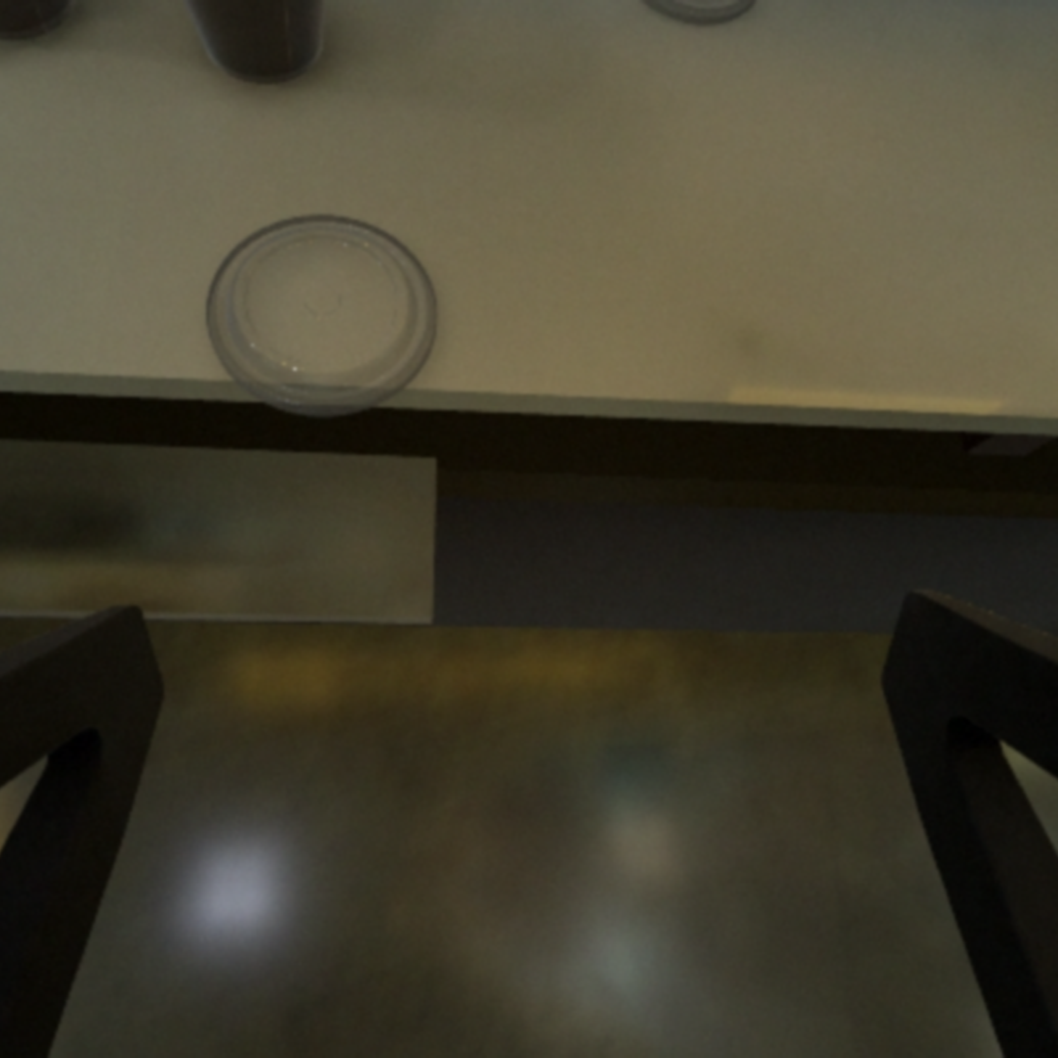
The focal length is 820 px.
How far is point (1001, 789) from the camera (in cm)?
8.2
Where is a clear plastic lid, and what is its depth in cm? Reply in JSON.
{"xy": [321, 371], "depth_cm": 32.2}
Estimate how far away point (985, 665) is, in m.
0.078
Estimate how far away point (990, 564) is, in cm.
83.8
